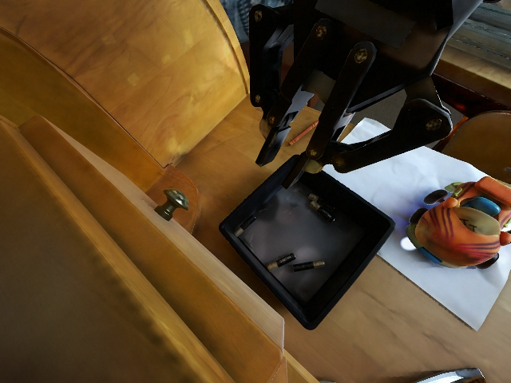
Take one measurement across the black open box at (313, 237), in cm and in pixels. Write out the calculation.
Actual span ≈ 17.2 cm
Edges: (260, 185), (356, 280)
Span in the image = √((356 − 260)² + (280 − 185)²) = 135 px
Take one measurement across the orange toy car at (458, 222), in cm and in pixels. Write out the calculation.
Actual span ≈ 12.1 cm
Edges: (458, 181), (458, 267)
Span in the image = 267 − 181 = 86 px
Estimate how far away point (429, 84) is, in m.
0.095
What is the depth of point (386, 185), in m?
0.324
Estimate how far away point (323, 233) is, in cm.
29.9
